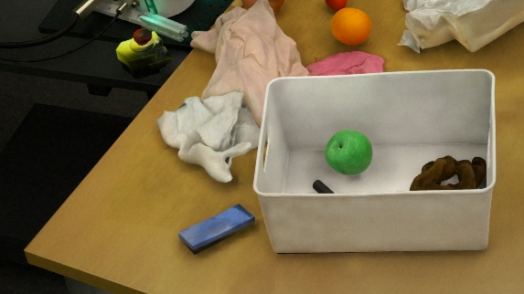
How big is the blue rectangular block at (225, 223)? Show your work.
True span ≈ 12.1 cm
Opposite edges: (184, 244), (249, 212)
Apparent span = √((249 − 184)² + (244 − 212)²) = 72 px
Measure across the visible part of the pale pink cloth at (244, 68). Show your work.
True span ≈ 20.0 cm
Opposite edges: (201, 95), (292, 39)
Apparent span = √((292 − 201)² + (95 − 39)²) = 107 px
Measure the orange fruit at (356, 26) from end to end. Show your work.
True span ≈ 7.4 cm
Opposite edges: (331, 26), (371, 26)
Apparent span = 371 − 331 = 40 px
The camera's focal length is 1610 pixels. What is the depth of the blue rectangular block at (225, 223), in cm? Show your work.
Depth = focal length × true span ÷ apparent span = 1610 × 12.1 ÷ 72 = 270.6 cm
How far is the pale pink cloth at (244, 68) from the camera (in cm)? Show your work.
Depth = focal length × true span ÷ apparent span = 1610 × 20.0 ÷ 107 = 300.9 cm
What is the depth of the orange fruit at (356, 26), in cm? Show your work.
Depth = focal length × true span ÷ apparent span = 1610 × 7.4 ÷ 40 = 297.9 cm
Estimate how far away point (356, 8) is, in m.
3.08
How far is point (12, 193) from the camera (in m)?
3.82
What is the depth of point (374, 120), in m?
2.74
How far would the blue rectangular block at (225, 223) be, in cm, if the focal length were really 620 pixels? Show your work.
Depth = focal length × true span ÷ apparent span = 620 × 12.1 ÷ 72 = 104.2 cm
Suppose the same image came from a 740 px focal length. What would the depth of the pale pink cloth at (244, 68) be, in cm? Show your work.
Depth = focal length × true span ÷ apparent span = 740 × 20.0 ÷ 107 = 138.3 cm
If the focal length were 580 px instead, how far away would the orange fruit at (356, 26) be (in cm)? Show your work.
Depth = focal length × true span ÷ apparent span = 580 × 7.4 ÷ 40 = 107.3 cm
